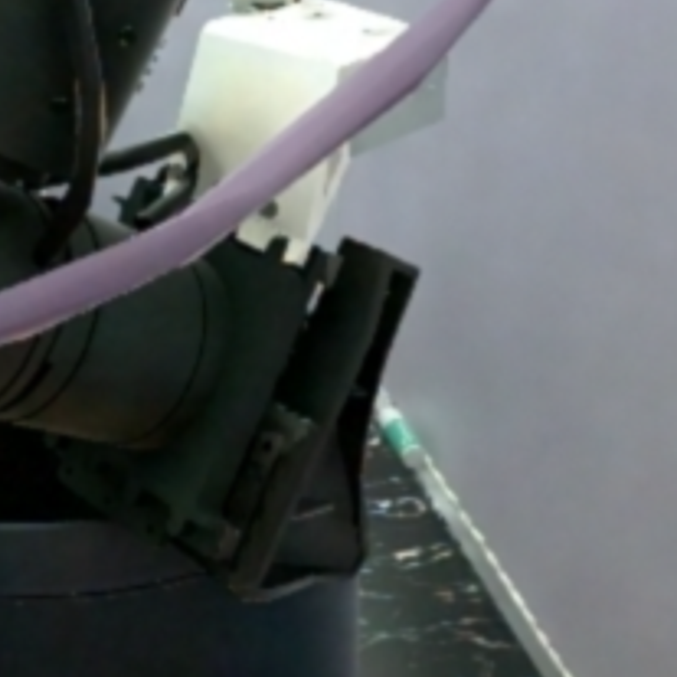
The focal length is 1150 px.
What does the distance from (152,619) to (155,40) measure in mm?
194

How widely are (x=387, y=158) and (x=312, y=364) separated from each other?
670mm

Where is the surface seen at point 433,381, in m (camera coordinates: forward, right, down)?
(0.903, 0.072, 0.034)

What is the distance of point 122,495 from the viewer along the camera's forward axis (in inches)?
12.49

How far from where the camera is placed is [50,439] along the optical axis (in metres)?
0.34

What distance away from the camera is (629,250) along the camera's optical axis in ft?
1.92

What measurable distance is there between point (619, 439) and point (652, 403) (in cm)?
4.2

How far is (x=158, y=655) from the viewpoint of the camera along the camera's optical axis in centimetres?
37.0

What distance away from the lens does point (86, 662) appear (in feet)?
1.19

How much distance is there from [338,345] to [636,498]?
334 mm

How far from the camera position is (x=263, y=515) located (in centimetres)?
30.8

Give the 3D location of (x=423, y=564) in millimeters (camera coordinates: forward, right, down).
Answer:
(779, 57, 154)

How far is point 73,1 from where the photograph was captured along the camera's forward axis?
0.22 meters

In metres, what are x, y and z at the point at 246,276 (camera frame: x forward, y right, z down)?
(0.307, -0.025, -0.016)

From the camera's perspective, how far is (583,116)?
2.025 feet

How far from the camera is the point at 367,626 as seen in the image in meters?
0.72
